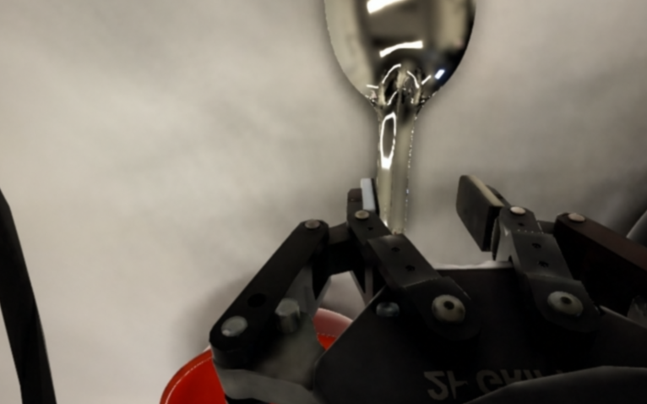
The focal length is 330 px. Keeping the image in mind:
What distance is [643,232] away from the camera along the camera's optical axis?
18.3 cm

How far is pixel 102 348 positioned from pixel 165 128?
191 millimetres

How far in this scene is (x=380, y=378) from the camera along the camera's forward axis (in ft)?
0.22

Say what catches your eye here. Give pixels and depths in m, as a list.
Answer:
- large steel serving spoon (415, 19): 0.135 m

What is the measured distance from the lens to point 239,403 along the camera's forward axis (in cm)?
8.4

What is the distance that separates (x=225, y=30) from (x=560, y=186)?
0.700ft

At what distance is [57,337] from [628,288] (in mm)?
345

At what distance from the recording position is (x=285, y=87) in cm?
17.6

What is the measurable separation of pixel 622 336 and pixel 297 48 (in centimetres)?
16.7

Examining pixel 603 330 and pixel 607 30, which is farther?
pixel 607 30

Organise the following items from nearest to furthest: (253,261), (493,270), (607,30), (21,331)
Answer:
(21,331), (493,270), (607,30), (253,261)

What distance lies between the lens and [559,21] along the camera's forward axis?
0.15 m

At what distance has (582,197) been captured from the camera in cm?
19.7

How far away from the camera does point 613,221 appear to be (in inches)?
8.04

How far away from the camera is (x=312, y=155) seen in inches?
7.59

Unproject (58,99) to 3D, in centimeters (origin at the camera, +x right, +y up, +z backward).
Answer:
(-13.6, 5.4, -18.5)

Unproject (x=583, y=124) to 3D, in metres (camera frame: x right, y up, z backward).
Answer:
(0.151, 0.045, -0.176)

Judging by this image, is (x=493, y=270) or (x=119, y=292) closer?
(x=493, y=270)
